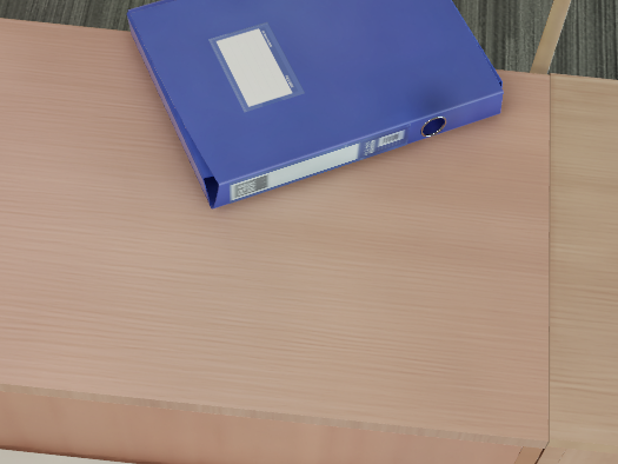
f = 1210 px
camera range to the blue folder located at (252, 67) (inches):
47.5
depth at the spot at (349, 53) (inches):
48.0
viewer distance to the spot at (30, 267) (inches):
44.2
